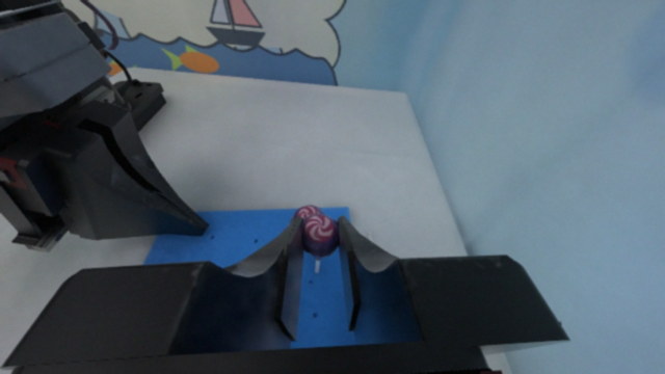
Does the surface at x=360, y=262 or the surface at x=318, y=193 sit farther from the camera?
surface at x=318, y=193
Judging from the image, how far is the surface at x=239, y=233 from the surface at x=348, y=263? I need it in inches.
6.7
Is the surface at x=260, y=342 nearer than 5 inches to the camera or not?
Yes
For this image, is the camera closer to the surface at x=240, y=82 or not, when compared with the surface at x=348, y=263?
No
